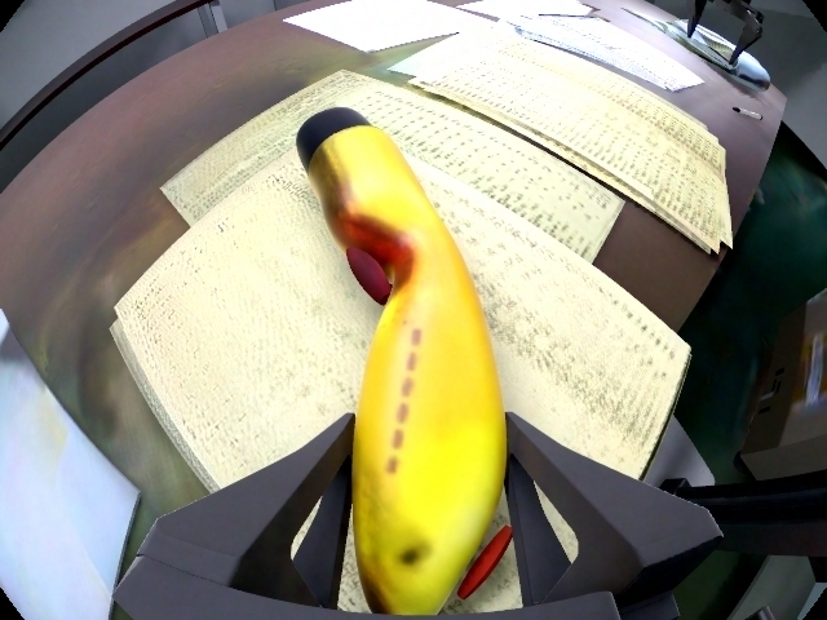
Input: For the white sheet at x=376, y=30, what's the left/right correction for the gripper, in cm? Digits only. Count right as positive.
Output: -5.6
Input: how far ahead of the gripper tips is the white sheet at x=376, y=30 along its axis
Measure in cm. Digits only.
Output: 33.9
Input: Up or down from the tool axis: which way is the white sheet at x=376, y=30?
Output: up
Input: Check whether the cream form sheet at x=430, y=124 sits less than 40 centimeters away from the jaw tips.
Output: yep
